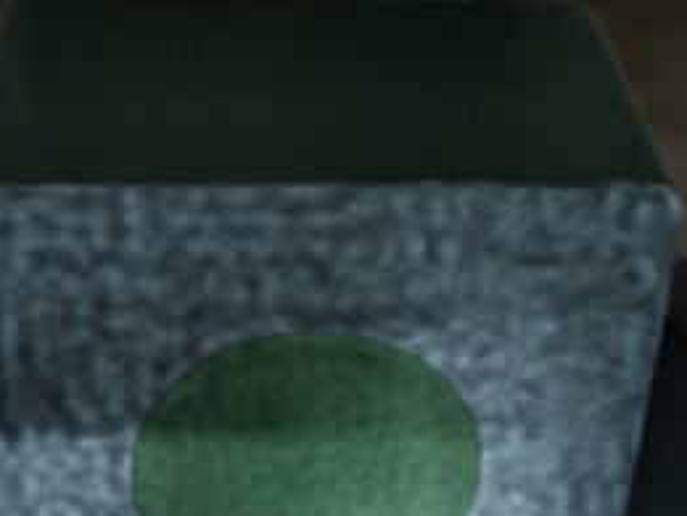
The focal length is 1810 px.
How far does the camera sit from the point at (365, 464)? -> 0.100 m
Determine whether the point at (384, 485) is positioned at a distance of less than 0.05 m from the camera. True or false? -> False
Camera distance of the point at (421, 416)? -> 0.098 m
Camera-to-point at (188, 231) range? -> 0.090 m
Straight-line distance, the point at (537, 112) to the point at (136, 88)? -> 0.021 m
the point at (537, 112) further than 0.2 m from cam
True or false? -> False
So how far away from us is the point at (556, 387) in this picture? -> 0.098 m
